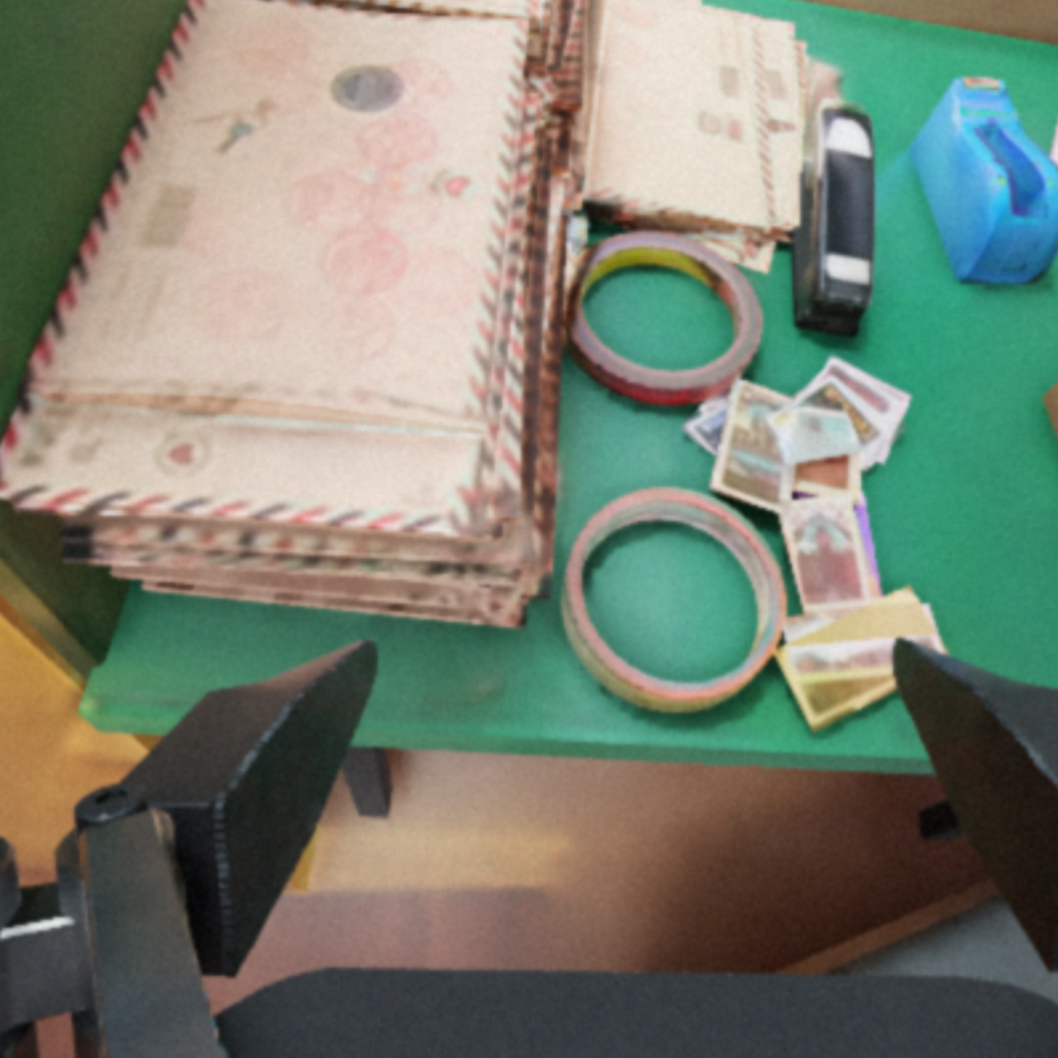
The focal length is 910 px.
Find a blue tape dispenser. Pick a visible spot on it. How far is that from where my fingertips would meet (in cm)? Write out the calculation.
Where the fingertips would meet: pixel (634, 642), depth ≈ 16.1 cm
Blue tape dispenser: pixel (1000, 227), depth ≈ 47.0 cm
Ahead = object depth - fingertip depth = 47.0 - 16.1 = 30.9 cm
Right of the fingertips ≈ 19.4 cm
Down from the fingertips ≈ -13.9 cm
Total distance = sqrt(ahead^2 + right^2 + down^2) = sqrt(30.9^2 + 19.4^2 + (-13.9)^2) = 39.0 cm
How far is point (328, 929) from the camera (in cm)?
90.2
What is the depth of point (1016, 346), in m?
0.478
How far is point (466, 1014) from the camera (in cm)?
6.5
